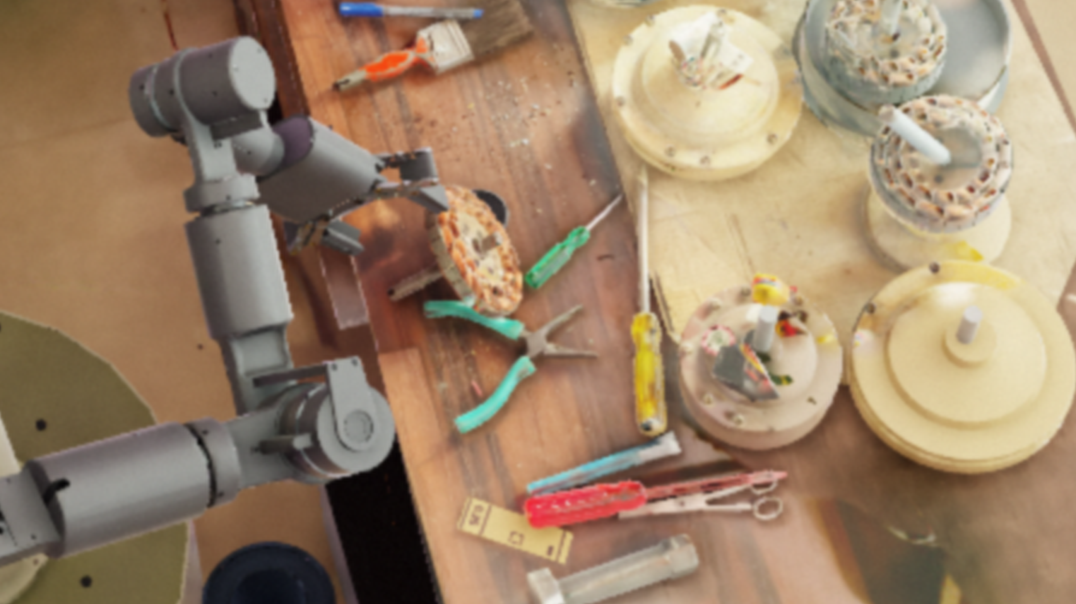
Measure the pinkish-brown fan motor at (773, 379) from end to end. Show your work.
Actual size ≈ 14.7 cm
Edges: (699, 305), (816, 423)
Apparent size = √((816 - 699)² + (423 - 305)²) = 166 px
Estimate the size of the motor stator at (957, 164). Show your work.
Actual size ≈ 12.9 cm
Edges: (866, 164), (1013, 164)
Apparent size = 1013 - 866 = 147 px
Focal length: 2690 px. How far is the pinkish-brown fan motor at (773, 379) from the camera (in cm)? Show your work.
Distance from the camera = focal length × actual size / apparent size = 2690 × 14.7 / 166 = 238.2 cm
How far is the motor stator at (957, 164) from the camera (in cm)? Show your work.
Distance from the camera = focal length × actual size / apparent size = 2690 × 12.9 / 147 = 236.1 cm
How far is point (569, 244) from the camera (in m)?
2.500
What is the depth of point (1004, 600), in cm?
232.9
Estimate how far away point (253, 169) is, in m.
2.174
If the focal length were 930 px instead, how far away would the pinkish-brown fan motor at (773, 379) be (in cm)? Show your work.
Distance from the camera = focal length × actual size / apparent size = 930 × 14.7 / 166 = 82.4 cm
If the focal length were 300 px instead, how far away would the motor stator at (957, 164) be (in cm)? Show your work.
Distance from the camera = focal length × actual size / apparent size = 300 × 12.9 / 147 = 26.3 cm
